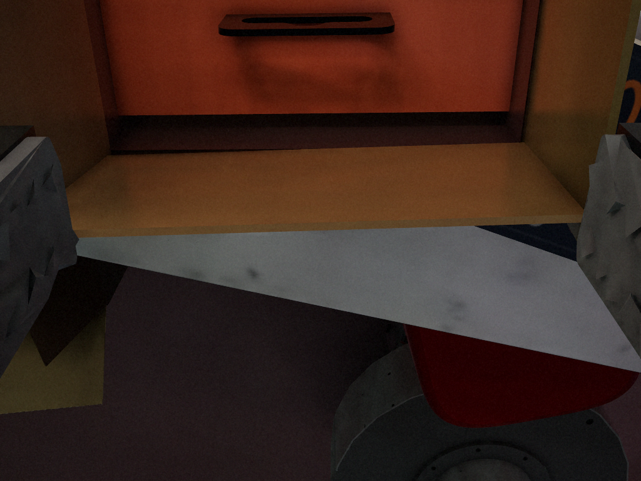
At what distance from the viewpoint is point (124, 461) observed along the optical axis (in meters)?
1.67

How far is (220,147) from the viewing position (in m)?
0.18

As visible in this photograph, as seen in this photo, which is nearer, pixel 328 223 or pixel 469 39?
pixel 328 223

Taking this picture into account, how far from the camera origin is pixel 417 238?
411 mm

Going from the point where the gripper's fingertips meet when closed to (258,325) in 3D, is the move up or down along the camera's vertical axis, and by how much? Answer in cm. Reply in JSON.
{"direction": "down", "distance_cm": 19.2}

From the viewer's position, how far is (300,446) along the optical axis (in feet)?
5.38

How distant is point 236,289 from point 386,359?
1.226ft

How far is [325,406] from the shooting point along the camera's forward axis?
157.6 centimetres

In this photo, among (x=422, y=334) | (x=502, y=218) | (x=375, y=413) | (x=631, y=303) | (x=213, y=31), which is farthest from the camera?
(x=375, y=413)

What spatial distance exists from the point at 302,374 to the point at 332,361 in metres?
0.08

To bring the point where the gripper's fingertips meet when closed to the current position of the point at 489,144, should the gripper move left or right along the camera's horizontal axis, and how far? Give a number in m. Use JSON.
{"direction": "right", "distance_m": 0.044}

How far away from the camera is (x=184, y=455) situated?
165.8cm

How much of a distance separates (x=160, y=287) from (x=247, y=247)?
3.449ft

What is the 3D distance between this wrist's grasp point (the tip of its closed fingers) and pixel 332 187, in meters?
0.07

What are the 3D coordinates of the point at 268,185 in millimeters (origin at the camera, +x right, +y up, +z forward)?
(-11, 12, 147)

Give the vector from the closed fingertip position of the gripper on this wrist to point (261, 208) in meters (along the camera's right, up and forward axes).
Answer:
(-0.012, 0.002, 0.062)

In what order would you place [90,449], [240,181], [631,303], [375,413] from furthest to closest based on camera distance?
[90,449] → [375,413] → [240,181] → [631,303]

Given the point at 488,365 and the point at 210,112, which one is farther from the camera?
the point at 488,365

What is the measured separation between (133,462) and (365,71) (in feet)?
5.52

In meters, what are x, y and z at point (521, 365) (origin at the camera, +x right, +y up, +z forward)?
(0.271, -0.168, 0.895)

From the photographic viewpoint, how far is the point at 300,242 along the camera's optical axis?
16.28 inches

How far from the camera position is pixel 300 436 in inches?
63.87

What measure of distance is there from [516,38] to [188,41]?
8.6cm

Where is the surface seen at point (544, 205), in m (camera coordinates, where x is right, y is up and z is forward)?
(0.044, 0.007, 0.129)

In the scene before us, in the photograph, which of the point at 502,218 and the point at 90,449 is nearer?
the point at 502,218

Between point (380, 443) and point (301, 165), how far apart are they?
1073 mm

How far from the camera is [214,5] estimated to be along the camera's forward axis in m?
0.17
